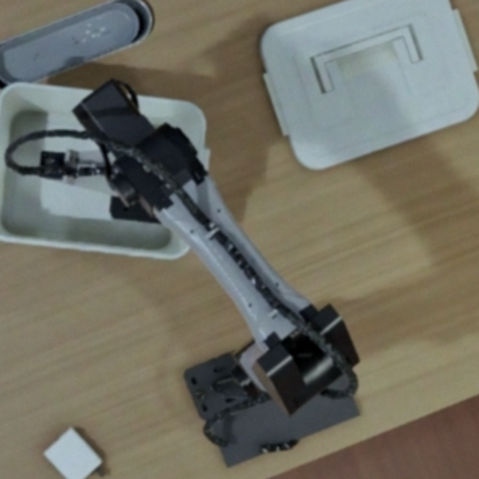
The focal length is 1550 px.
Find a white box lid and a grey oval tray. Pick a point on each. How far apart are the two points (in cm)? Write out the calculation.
White box lid: at (425, 67), depth ≈ 194.9 cm
Grey oval tray: at (113, 23), depth ≈ 196.2 cm
Offset in the image plane ≈ 39.8 cm
Depth offset = 196.2 − 194.9 = 1.3 cm
Total distance = √(offset in the image plane² + depth offset²) = √(39.8² + 1.3²) = 39.8 cm
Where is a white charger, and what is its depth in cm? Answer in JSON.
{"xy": [65, 456], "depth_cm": 190.8}
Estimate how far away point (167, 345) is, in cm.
194.3
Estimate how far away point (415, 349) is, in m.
1.963
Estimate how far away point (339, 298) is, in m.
1.956
